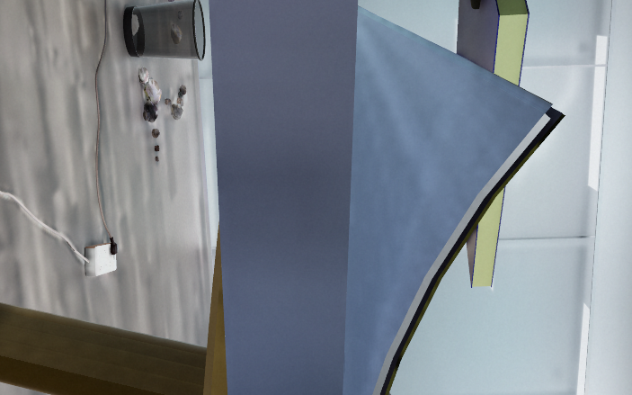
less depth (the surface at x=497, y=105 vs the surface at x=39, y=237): the surface at x=497, y=105
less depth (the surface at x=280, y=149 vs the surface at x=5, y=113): the surface at x=280, y=149
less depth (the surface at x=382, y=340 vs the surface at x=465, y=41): the surface at x=382, y=340
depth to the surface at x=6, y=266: 66.5in
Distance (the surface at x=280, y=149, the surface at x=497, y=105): 0.8in
